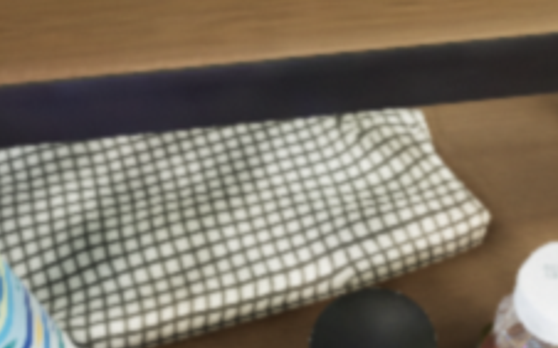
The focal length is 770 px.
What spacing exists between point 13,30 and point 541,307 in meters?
0.239

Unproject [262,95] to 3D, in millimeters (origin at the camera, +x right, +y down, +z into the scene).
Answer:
(-2, -10, 103)

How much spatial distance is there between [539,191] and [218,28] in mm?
430

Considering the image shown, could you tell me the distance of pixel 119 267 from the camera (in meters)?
0.476

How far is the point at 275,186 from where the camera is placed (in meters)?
0.503

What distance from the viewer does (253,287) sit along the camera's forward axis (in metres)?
0.462

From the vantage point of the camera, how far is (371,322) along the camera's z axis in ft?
1.019

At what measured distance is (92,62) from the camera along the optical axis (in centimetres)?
10.2

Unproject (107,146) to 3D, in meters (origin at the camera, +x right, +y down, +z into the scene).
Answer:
(-0.112, -0.017, 0.537)

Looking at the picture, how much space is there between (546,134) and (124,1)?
46.1 centimetres

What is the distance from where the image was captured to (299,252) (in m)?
0.471

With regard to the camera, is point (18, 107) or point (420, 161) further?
point (420, 161)

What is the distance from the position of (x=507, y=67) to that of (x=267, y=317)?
1.235 ft

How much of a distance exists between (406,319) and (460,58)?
22.5 centimetres

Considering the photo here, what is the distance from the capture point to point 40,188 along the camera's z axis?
51.8 cm

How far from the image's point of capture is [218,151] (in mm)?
527

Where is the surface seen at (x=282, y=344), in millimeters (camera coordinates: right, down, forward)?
(2, 100, 451)

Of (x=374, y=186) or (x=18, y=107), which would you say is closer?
(x=18, y=107)

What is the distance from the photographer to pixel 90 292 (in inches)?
18.45
